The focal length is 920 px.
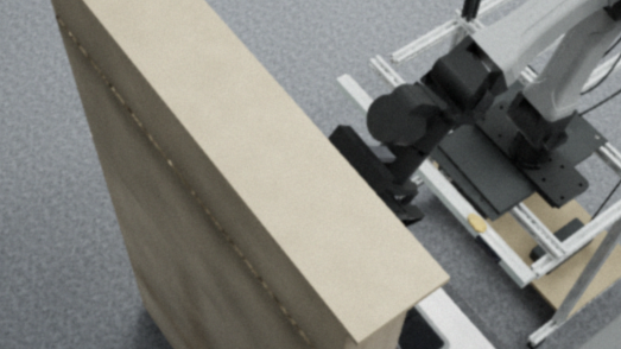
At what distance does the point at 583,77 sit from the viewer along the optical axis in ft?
4.121

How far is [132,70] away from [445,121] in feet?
1.242

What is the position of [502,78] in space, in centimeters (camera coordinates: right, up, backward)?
(22.8, 11.3, -108.2)

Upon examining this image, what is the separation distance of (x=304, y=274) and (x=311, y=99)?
1463mm

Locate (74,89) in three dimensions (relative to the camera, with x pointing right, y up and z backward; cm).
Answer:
(-58.9, 21.2, -229.7)

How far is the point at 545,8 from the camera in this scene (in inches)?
42.26

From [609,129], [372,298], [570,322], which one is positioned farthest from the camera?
[609,129]

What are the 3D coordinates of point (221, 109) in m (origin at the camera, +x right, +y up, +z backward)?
(-0.094, 0.068, -0.967)

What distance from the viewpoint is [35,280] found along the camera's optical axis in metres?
2.023

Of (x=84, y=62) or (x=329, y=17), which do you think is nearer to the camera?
(x=84, y=62)

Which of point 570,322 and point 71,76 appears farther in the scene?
point 71,76

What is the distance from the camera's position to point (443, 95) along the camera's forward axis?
1.114 meters

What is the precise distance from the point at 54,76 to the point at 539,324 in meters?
1.322

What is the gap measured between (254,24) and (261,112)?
4.924 feet

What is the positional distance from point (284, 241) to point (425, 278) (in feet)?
0.460

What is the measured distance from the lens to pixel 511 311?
6.621 feet

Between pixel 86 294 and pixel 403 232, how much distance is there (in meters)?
1.270

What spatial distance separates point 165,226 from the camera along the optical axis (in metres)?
1.308

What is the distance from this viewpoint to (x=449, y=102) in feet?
3.661

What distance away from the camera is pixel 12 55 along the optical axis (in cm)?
234.8

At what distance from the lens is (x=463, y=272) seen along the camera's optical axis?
2065 millimetres

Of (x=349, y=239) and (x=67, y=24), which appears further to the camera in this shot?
(x=67, y=24)

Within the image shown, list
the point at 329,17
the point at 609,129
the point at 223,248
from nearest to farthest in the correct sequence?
1. the point at 223,248
2. the point at 609,129
3. the point at 329,17
